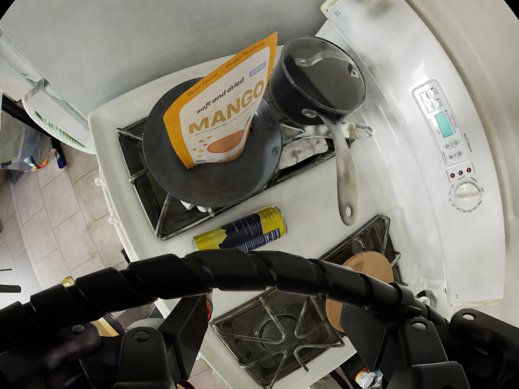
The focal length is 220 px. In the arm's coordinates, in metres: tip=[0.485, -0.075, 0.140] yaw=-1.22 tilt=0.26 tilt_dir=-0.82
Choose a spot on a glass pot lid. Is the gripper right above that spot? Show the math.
Glass pot lid: at (339, 77)
Going straight down, the gripper lands at: (228, 244)
Error right in the picture ≈ 0.165 m
Error up in the picture ≈ 0.264 m
Picture right, in the arm's axes = (cos(yaw), sin(yaw)) = (cos(-1.22), sin(-1.22)) = (0.344, -0.939)
Picture up, in the arm's axes = (-sin(yaw), cos(yaw)) = (0.939, 0.344)
Move = error right × picture right + error up × picture up = 0.165 × (0.344, -0.939) + 0.264 × (0.939, 0.344) = (0.305, -0.064) m
Goal = tip + move = (0.485, -0.075) + (0.305, -0.064) = (0.790, -0.139) m
Length of the move = √(0.305² + (-0.064)²) = 0.312 m
Lined up (within 0.02 m)? 0.312 ≥ 0.02, so no
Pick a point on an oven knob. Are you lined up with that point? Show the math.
Oven knob: at (465, 199)
Going straight down, the gripper lands at: (228, 244)
Error right in the picture ≈ 0.370 m
Error up in the picture ≈ 0.057 m
Picture right, in the arm's axes = (cos(yaw), sin(yaw)) = (cos(-1.22), sin(-1.22)) = (0.344, -0.939)
Picture up, in the arm's axes = (-sin(yaw), cos(yaw)) = (0.939, 0.344)
Move = error right × picture right + error up × picture up = 0.370 × (0.344, -0.939) + 0.057 × (0.939, 0.344) = (0.181, -0.328) m
Goal = tip + move = (0.485, -0.075) + (0.181, -0.328) = (0.666, -0.403) m
Length of the move = √(0.181² + (-0.328)²) = 0.375 m
Lined up (within 0.02 m)? 0.375 ≥ 0.02, so no
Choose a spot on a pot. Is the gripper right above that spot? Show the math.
Pot: at (285, 100)
Going straight down, the gripper lands at: (228, 244)
Error right in the picture ≈ 0.084 m
Error up in the picture ≈ 0.228 m
Picture right, in the arm's axes = (cos(yaw), sin(yaw)) = (cos(-1.22), sin(-1.22)) = (0.344, -0.939)
Picture up, in the arm's axes = (-sin(yaw), cos(yaw)) = (0.939, 0.344)
Move = error right × picture right + error up × picture up = 0.084 × (0.344, -0.939) + 0.228 × (0.939, 0.344) = (0.243, 0.000) m
Goal = tip + move = (0.485, -0.075) + (0.243, 0.000) = (0.728, -0.075) m
Length of the move = √(0.243² + 0.000²) = 0.243 m
Lined up (within 0.02 m)? 0.243 ≥ 0.02, so no
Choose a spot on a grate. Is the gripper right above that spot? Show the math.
Grate: at (389, 221)
Going straight down, the gripper lands at: (228, 244)
Error right in the picture ≈ 0.346 m
Error up in the picture ≈ 0.024 m
Picture right, in the arm's axes = (cos(yaw), sin(yaw)) = (cos(-1.22), sin(-1.22)) = (0.344, -0.939)
Picture up, in the arm's axes = (-sin(yaw), cos(yaw)) = (0.939, 0.344)
Move = error right × picture right + error up × picture up = 0.346 × (0.344, -0.939) + 0.024 × (0.939, 0.344) = (0.142, -0.317) m
Goal = tip + move = (0.485, -0.075) + (0.142, -0.317) = (0.627, -0.392) m
Length of the move = √(0.142² + (-0.317)²) = 0.347 m
Lined up (within 0.02 m)? 0.347 ≥ 0.02, so no
